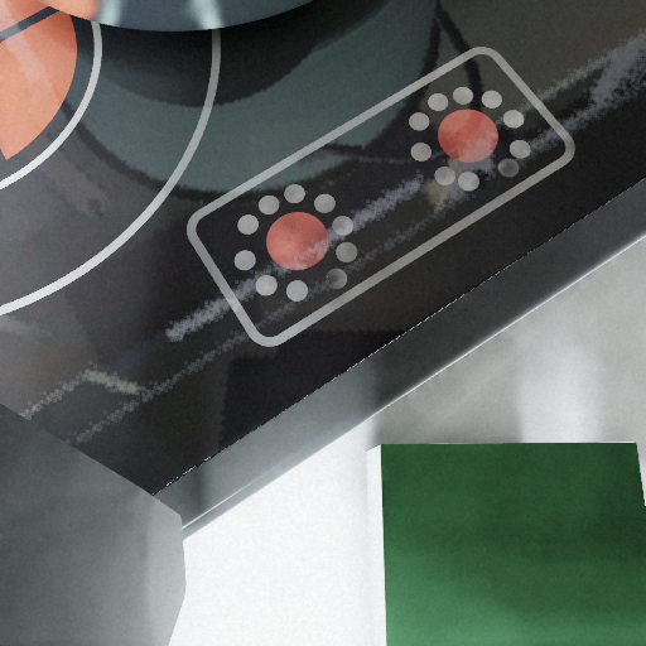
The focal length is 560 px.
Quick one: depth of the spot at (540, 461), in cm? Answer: 5.7 centimeters
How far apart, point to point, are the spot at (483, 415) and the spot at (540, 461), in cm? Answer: 3.8 centimeters
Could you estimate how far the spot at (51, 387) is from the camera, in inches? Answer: 3.7 inches
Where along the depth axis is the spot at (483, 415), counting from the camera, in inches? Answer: 3.7 inches
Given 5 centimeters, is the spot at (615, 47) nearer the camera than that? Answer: no
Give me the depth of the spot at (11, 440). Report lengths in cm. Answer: 3.5 centimeters
